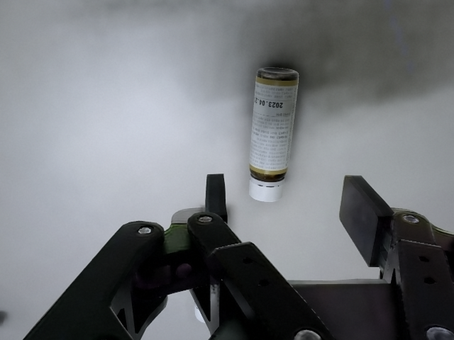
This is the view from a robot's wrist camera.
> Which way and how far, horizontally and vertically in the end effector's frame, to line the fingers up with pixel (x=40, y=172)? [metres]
To center pixel (x=40, y=172) on the tool axis, the gripper moves 0.140 m to the left and 0.023 m down.
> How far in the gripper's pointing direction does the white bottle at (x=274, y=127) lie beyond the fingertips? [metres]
0.057 m more.
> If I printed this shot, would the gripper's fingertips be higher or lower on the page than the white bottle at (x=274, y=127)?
The gripper's fingertips are lower in the shot.
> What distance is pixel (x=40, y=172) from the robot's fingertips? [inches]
My estimate: 6.5 in.
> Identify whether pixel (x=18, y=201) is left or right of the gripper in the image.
Looks like left.
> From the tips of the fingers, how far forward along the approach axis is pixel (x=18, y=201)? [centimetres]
Around 8.3 cm to go.
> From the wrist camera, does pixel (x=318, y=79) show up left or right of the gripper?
Right, that's it.
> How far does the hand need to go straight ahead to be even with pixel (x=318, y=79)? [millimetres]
Estimated 81 mm.
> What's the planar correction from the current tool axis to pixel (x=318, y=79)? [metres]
It's 0.035 m to the right and 0.035 m up.
